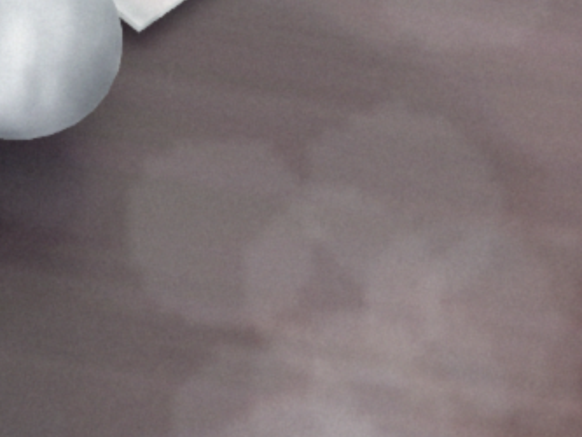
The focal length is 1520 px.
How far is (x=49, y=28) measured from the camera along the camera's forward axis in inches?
15.11

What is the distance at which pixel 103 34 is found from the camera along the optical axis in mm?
395

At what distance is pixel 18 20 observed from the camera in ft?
1.252

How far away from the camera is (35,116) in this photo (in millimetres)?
394

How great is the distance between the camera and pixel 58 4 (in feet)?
1.266

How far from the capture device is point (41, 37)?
15.09 inches

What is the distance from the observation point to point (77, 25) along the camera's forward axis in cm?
38.8
